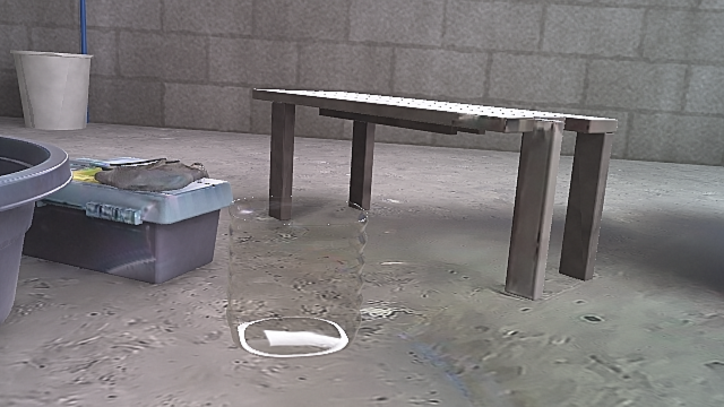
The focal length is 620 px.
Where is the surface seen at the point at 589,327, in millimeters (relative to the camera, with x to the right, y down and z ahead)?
(288, 157, 787)

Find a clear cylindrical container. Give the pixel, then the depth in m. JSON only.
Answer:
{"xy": [269, 286], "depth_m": 0.617}

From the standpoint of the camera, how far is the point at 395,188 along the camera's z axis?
5.495ft

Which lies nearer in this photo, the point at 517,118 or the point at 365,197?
the point at 517,118

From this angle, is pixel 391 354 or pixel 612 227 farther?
pixel 612 227

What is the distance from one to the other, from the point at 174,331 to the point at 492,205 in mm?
992

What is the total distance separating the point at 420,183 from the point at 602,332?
1.030 meters

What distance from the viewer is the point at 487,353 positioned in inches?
27.31

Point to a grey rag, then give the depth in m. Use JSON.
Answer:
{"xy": [144, 175], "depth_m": 0.828}

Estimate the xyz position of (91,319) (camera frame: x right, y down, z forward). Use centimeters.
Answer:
(-31.3, 13.4, 71.9)

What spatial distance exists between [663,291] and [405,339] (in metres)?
0.471

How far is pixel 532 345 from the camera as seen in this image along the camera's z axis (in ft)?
2.368

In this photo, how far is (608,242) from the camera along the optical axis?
1226mm

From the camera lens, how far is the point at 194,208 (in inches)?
33.30

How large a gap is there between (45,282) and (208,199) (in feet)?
0.779

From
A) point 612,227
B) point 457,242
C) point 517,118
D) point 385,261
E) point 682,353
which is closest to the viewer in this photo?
point 682,353

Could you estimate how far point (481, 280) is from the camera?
94.3 cm

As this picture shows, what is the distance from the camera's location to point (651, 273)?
40.87 inches

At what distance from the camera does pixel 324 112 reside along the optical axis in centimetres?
129.3
